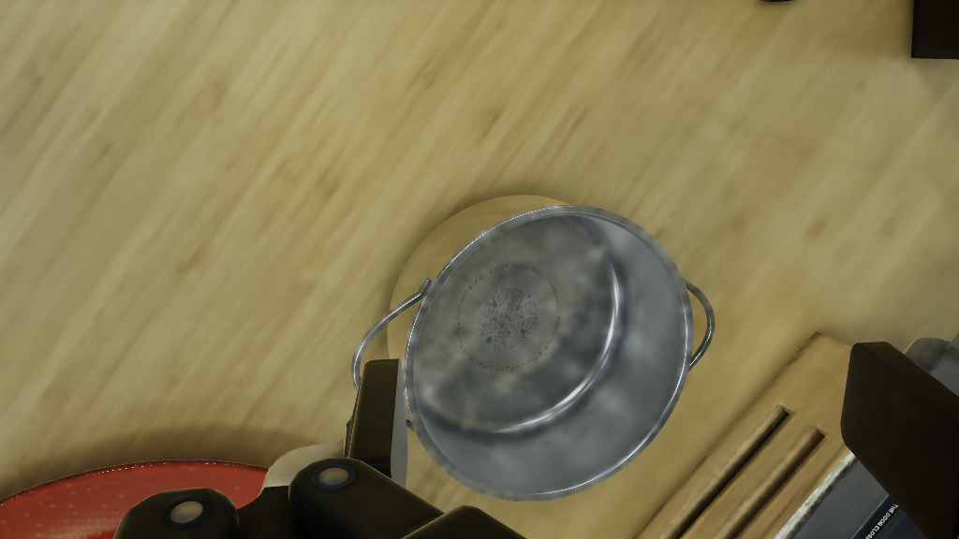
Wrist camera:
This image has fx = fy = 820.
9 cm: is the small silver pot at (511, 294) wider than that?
Yes.

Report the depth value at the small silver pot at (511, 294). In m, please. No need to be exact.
I'd say 0.36 m.

